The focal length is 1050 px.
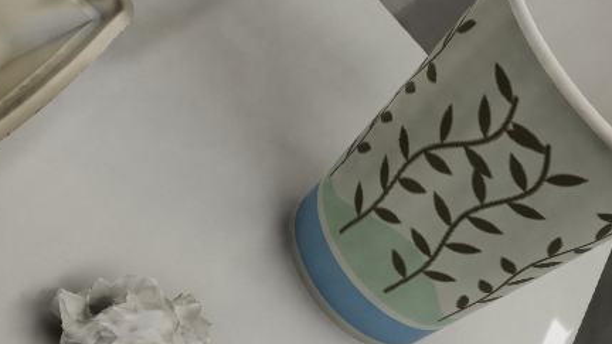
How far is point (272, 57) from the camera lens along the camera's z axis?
1.303 ft

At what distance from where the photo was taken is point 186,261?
0.302 meters

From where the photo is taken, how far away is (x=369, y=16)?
0.470 m

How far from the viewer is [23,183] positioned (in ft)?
0.921

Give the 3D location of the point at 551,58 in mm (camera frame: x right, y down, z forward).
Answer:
(60, -28, 254)

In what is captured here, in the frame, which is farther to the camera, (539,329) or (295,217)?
(539,329)

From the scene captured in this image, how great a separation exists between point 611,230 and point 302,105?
14.3 cm

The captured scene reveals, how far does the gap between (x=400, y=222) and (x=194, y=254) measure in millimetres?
60

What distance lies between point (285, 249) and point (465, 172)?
77 millimetres

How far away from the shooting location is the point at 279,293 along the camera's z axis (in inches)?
12.56

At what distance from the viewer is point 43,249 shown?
0.890 feet

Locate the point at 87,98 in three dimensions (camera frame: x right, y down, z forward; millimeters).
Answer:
(-65, -22, 317)

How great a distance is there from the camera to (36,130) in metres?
0.295

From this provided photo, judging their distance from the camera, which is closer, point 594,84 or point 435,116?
point 435,116

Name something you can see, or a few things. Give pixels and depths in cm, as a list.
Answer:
- paper cup [380, 237]: 30.4 cm

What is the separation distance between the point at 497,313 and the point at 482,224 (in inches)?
4.62

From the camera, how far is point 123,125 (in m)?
0.320

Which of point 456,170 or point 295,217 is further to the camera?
point 295,217
